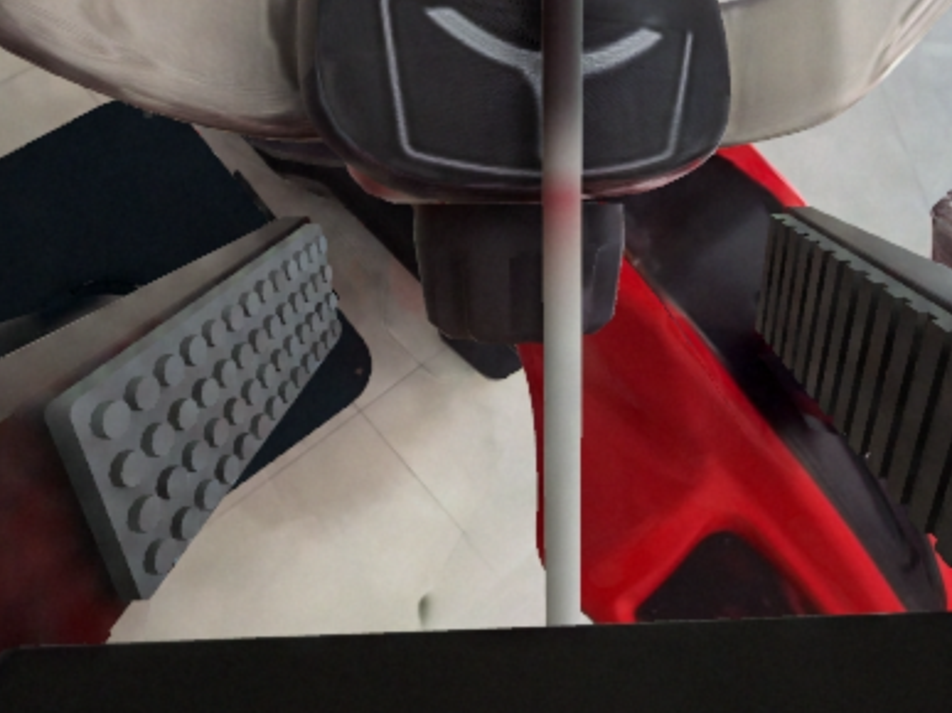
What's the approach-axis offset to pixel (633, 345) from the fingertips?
18.6 cm or so.
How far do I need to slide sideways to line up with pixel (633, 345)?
For pixel (633, 345): 5.2 cm right.
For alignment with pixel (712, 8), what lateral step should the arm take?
3.6 cm right, roughly.
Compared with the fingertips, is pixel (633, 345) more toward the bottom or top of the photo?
Pixel (633, 345) is closer to the bottom edge than the fingertips.
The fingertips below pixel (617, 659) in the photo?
No.
